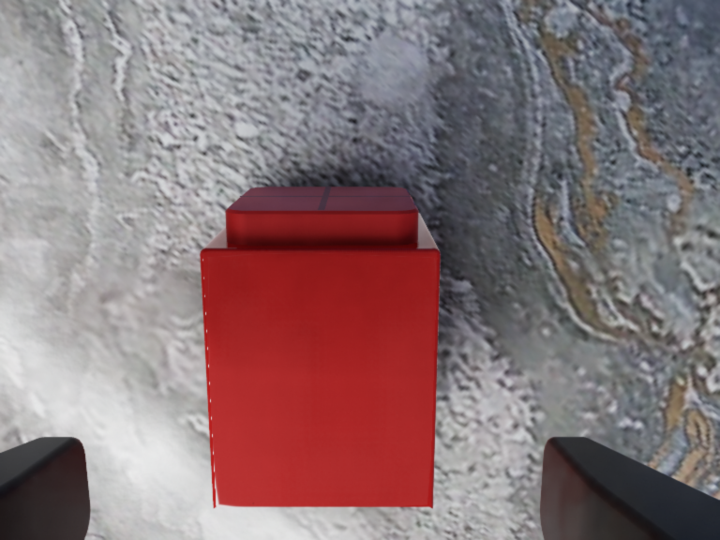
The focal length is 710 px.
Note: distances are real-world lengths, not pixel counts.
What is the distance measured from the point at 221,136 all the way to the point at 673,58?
78 mm

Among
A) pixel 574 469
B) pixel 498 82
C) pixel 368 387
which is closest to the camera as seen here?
pixel 574 469

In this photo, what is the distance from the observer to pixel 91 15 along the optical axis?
11.8 centimetres

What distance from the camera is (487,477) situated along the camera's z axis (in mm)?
139

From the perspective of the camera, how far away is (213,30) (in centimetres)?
11.9

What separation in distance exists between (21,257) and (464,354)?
0.271 feet

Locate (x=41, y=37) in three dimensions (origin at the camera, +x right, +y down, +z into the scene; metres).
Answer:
(-0.053, -0.039, 0.119)

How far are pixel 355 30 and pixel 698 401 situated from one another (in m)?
0.093

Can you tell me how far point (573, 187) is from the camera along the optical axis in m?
0.125

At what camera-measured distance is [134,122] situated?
122 mm

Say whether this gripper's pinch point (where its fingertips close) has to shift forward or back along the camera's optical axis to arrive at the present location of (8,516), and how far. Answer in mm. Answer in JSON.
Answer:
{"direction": "back", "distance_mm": 17}

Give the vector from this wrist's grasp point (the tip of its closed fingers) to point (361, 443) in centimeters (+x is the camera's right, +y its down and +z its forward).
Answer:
(0.5, 0.1, 2.4)

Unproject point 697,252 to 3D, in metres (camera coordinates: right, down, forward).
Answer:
(0.061, -0.003, 0.128)

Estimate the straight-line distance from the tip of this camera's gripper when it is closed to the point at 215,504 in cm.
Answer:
3.2

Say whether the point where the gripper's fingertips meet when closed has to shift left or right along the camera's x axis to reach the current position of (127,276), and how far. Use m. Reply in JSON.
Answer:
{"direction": "left", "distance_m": 0.037}

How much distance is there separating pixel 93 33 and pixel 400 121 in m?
0.054

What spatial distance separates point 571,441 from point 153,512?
0.320ft

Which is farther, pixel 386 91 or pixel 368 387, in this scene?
pixel 386 91

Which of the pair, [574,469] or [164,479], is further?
[164,479]

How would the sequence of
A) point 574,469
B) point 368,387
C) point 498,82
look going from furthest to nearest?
1. point 498,82
2. point 368,387
3. point 574,469

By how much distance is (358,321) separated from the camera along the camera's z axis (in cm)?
9.6

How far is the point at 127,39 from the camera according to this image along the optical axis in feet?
0.391

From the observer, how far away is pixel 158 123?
12.3cm

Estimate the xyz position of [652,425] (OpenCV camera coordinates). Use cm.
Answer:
(5.6, 3.0, 13.6)

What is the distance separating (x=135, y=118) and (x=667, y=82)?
0.299 feet

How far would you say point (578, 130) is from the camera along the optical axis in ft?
0.403
